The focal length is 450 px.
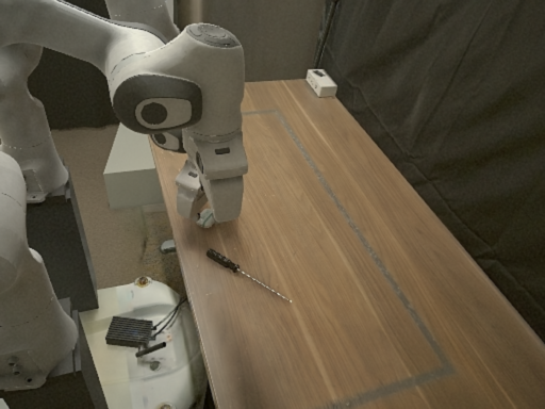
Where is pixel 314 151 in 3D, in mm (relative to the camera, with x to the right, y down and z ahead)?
(137, -172, 1463)

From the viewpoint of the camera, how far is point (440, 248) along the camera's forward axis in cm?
119.8

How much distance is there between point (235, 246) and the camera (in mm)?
1123

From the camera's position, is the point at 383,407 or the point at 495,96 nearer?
the point at 383,407

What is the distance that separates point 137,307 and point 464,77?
1.245 metres

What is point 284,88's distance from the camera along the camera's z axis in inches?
69.01

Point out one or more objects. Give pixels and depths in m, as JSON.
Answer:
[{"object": "black screwdriver", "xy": [234, 266], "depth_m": 1.048}, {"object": "white power strip box", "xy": [315, 80], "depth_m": 1.736}]

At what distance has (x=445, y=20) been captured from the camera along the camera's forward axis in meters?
1.250

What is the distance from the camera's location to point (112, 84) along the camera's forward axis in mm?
563

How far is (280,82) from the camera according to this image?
1788 millimetres

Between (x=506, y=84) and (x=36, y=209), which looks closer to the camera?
(x=506, y=84)

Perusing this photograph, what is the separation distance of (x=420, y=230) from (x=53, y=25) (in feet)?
3.313

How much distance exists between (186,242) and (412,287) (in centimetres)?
56.4

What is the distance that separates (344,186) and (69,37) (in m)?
0.916

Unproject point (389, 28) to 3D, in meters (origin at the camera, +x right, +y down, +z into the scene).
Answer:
(0.380, -0.574, 1.461)

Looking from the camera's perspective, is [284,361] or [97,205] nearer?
[284,361]

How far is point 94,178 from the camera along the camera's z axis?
100.45 inches

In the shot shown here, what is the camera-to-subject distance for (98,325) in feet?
4.898
